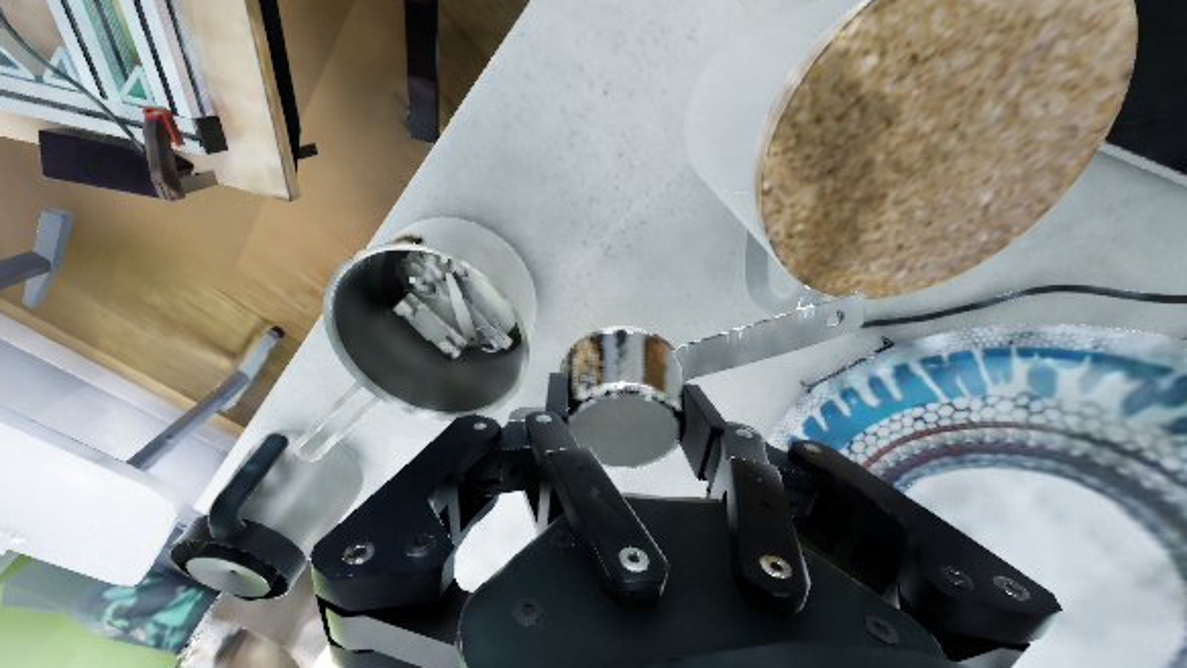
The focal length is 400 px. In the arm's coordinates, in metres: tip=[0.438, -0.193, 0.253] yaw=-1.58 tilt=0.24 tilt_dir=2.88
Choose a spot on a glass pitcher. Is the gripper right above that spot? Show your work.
Glass pitcher: at (758, 94)
Going straight down, the gripper lands at: (612, 223)
Gap right in the picture ≈ 0.044 m
Gap up in the picture ≈ 0.105 m
Picture right, in the arm's axes = (cos(yaw), sin(yaw)) = (cos(-1.58), sin(-1.58)) = (-0.009, -1.000)
Picture up, in the arm's axes = (-sin(yaw), cos(yaw)) = (1.000, -0.009)
Move = gap right × picture right + gap up × picture up = 0.044 × (-0.009, -1.000) + 0.105 × (1.000, -0.009) = (0.105, -0.045) m
New position = tip + move = (0.438, -0.193) + (0.105, -0.045) = (0.543, -0.238) m
Length of the move = √(0.105² + (-0.045)²) = 0.114 m
Lined up (within 0.02 m)? 0.114 ≥ 0.02, so no
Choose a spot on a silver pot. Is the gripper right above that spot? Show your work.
Silver pot: at (377, 349)
Going straight down, the gripper lands at: (612, 223)
Gap right in the picture ≈ -0.212 m
Gap up in the picture ≈ -0.127 m
Picture right, in the arm's axes = (cos(yaw), sin(yaw)) = (cos(-1.58), sin(-1.58)) = (-0.009, -1.000)
Picture up, in the arm's axes = (-sin(yaw), cos(yaw)) = (1.000, -0.009)
Move = gap right × picture right + gap up × picture up = -0.212 × (-0.009, -1.000) + (-0.127) × (1.000, -0.009) = (-0.125, 0.213) m
New position = tip + move = (0.438, -0.193) + (-0.125, 0.213) = (0.313, 0.020) m
Length of the move = √((-0.125)² + 0.213²) = 0.247 m
Lined up (within 0.02 m)? 0.247 ≥ 0.02, so no
